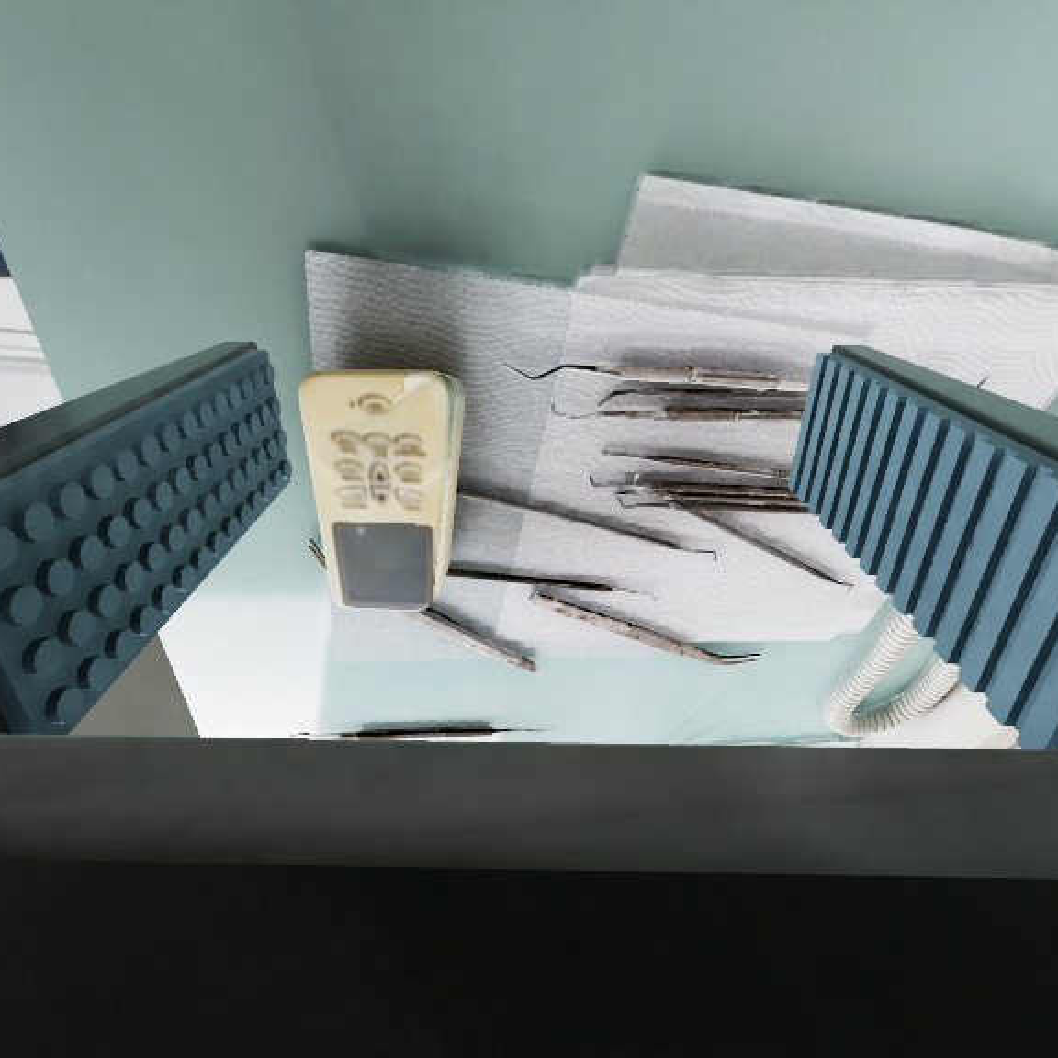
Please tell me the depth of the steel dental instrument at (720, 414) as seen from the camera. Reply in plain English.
The camera sees the steel dental instrument at (720, 414) at a depth of 24.1 cm.
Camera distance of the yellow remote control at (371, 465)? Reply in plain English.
Seen from the camera, the yellow remote control at (371, 465) lies at a depth of 21.6 cm.
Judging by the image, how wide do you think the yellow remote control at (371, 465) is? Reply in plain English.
From the image, the width of the yellow remote control at (371, 465) is estimated at 5.1 cm.
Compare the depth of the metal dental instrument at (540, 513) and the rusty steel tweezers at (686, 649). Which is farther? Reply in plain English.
Between the metal dental instrument at (540, 513) and the rusty steel tweezers at (686, 649), the one lying at greater depth is the rusty steel tweezers.
